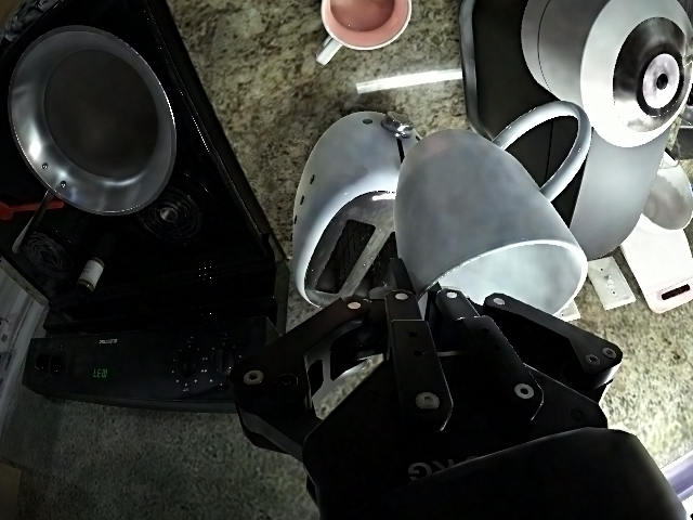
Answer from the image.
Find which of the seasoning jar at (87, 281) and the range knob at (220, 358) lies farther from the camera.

The seasoning jar.

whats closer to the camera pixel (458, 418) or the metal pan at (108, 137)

Pixel (458, 418).

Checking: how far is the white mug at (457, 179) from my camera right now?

About 5.8 inches.

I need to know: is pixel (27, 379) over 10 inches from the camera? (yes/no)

Yes.

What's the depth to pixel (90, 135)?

About 15.4 inches.

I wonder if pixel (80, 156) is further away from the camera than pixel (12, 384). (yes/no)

No.

